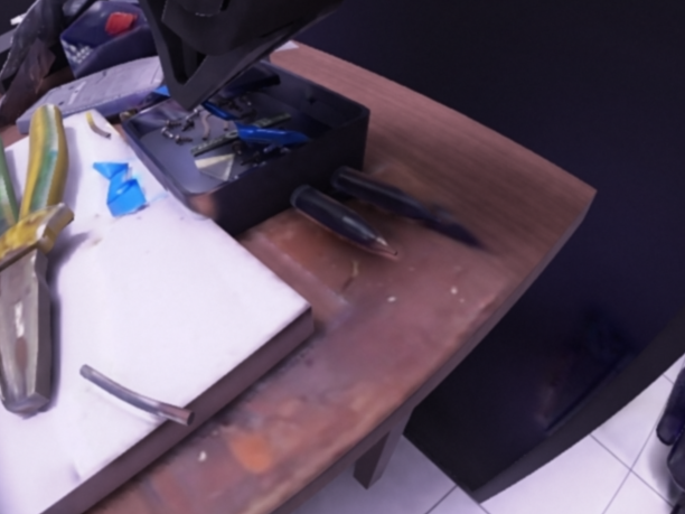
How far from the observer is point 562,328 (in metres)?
0.373

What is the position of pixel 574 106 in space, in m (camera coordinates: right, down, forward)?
(0.165, -0.104, 0.261)

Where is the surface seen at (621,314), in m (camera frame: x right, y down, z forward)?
(0.236, 0.051, 0.311)

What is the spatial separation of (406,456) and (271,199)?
0.759 meters

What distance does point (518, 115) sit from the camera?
301 millimetres

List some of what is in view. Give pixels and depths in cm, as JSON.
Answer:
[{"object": "yellow green pliers", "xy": [24, 312], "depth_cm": 11.9}, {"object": "blue tape scrap", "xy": [124, 201], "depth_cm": 17.1}]

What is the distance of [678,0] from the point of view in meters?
0.164

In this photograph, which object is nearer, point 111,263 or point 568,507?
point 111,263

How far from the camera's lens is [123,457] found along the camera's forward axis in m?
0.104

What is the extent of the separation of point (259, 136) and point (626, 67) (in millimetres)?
232

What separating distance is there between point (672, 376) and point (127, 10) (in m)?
1.309

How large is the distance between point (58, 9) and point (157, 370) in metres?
0.339

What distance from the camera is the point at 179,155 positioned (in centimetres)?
19.8

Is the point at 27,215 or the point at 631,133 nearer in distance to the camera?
the point at 27,215

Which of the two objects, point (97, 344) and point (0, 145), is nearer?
point (97, 344)

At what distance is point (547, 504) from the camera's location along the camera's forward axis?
2.321ft

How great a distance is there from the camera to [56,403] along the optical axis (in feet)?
0.364

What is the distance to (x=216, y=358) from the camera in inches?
4.94
